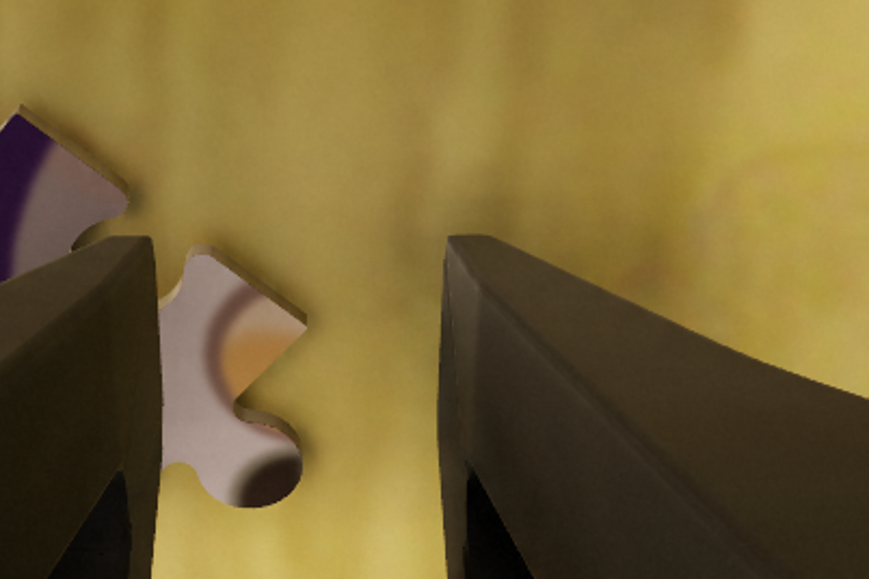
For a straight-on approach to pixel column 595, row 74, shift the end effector 24 mm right and 3 mm up.
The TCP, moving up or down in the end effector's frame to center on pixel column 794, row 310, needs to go 20 mm down.
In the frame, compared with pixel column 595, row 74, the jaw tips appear lower.
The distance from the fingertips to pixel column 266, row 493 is 48 mm.
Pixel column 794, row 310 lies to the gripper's right.
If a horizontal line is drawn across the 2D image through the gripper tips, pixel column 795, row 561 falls below it.
